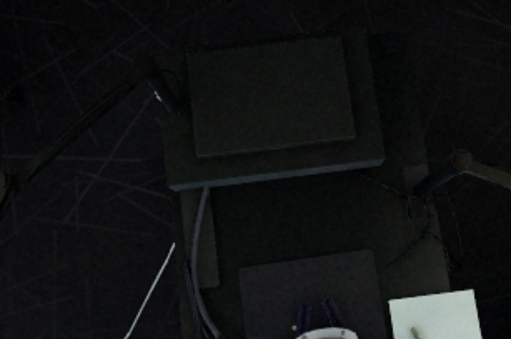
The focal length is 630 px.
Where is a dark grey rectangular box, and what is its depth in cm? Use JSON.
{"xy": [262, 83], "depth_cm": 138.6}
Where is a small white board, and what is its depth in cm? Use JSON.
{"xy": [445, 333], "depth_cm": 137.5}
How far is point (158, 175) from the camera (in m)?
2.348
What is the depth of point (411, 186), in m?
1.438
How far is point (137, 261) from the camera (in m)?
2.282
